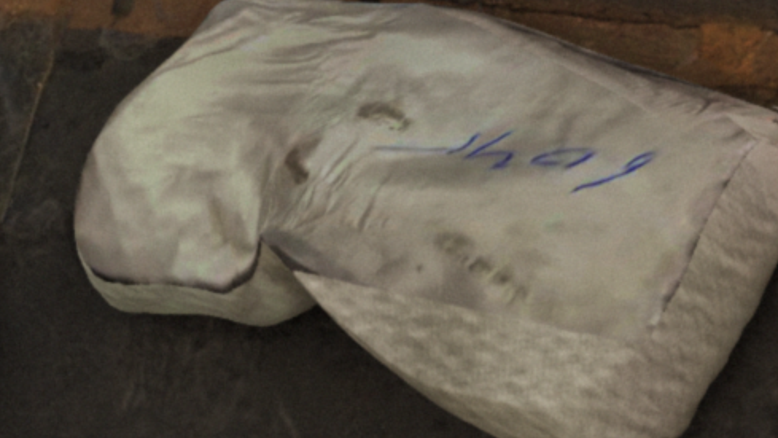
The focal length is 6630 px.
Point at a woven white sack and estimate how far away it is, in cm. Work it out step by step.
Pixel: (575, 231)
Opposite edges: (122, 99), (754, 314)
Span in pixels = √((754 - 122)² + (314 - 99)²) = 668 px
True span ≈ 44.6 cm
Distance from the camera = focal length × true span / span in pixels = 6630 × 44.6 / 668 = 442.7 cm
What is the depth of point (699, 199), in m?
4.097
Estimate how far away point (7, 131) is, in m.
4.457
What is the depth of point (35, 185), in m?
4.431
